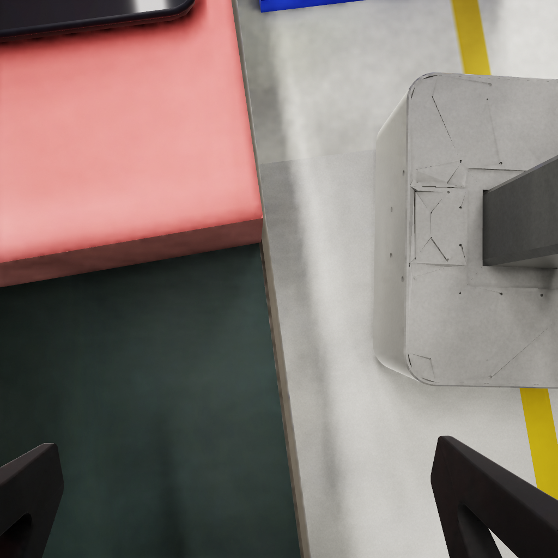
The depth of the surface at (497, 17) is 39.9 inches.
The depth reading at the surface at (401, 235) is 29.1 inches.
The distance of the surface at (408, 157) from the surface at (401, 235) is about 4.9 inches.
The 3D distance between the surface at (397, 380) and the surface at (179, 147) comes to 35.3 inches.
